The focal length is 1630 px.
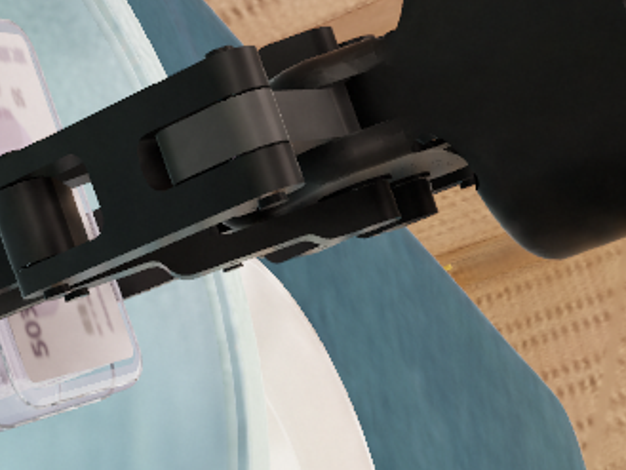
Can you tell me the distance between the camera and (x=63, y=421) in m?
0.46

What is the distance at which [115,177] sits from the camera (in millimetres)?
272

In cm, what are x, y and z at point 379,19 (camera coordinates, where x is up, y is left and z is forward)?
(15.7, -4.9, 119.7)

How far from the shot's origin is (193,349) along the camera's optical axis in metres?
0.46

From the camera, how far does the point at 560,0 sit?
0.27m

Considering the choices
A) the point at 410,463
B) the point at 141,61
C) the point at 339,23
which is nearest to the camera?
the point at 141,61

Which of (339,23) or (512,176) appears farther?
(339,23)

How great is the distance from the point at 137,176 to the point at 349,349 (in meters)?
0.53

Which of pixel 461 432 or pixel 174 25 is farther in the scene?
pixel 461 432

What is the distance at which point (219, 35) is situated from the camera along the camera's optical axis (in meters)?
0.78

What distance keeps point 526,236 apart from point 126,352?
0.371 ft

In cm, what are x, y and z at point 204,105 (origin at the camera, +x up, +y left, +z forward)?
(2.1, 1.8, 26.3)

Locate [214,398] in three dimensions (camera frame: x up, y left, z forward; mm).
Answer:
(-45, 27, 449)

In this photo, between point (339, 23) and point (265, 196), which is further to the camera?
point (339, 23)

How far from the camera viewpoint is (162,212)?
10.58 inches

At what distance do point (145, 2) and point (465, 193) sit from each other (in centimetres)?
82.5

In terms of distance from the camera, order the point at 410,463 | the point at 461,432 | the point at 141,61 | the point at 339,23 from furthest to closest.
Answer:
the point at 339,23
the point at 461,432
the point at 410,463
the point at 141,61

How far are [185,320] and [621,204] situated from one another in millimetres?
196

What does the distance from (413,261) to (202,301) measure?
480mm

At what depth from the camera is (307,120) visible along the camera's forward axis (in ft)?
0.91

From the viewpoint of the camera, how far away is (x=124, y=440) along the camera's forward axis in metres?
0.45

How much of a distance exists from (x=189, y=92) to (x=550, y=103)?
0.06 meters

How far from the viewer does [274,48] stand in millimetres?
308
